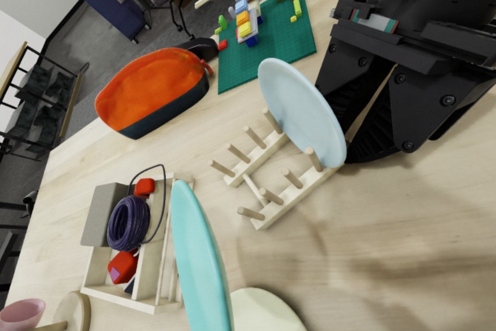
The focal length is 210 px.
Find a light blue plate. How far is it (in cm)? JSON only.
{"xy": [285, 98], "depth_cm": 20.5}
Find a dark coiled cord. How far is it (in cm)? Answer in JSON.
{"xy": [135, 218], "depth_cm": 27.4}
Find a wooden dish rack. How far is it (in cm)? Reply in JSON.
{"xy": [273, 209], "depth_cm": 22.5}
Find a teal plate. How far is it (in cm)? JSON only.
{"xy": [196, 224], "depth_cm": 13.2}
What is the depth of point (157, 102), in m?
0.37
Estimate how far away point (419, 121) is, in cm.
13.6
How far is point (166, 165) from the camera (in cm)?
37.3
